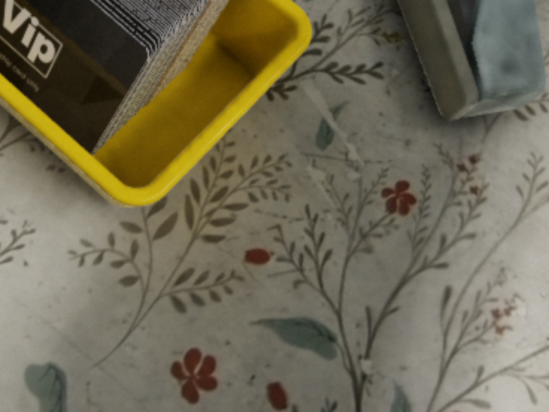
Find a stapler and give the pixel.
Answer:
[452,27]

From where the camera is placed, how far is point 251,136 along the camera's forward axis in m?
0.277

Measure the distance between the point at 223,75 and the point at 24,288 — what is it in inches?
4.39

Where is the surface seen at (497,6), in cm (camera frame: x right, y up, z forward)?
(8.8, 8.0, 29.6)

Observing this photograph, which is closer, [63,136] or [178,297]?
[63,136]

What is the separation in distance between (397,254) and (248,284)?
0.060 m

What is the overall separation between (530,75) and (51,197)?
190 millimetres

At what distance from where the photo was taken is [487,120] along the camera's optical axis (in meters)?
0.308

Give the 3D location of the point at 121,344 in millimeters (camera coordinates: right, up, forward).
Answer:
(-53, -47, 240)

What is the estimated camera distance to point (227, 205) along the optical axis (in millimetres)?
266

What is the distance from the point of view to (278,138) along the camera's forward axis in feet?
0.919

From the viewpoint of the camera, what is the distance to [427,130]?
0.299 m

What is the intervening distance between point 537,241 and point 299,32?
0.129 m

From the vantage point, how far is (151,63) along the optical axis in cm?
23.1

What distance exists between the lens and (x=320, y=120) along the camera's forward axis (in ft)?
0.943

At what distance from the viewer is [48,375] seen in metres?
0.230
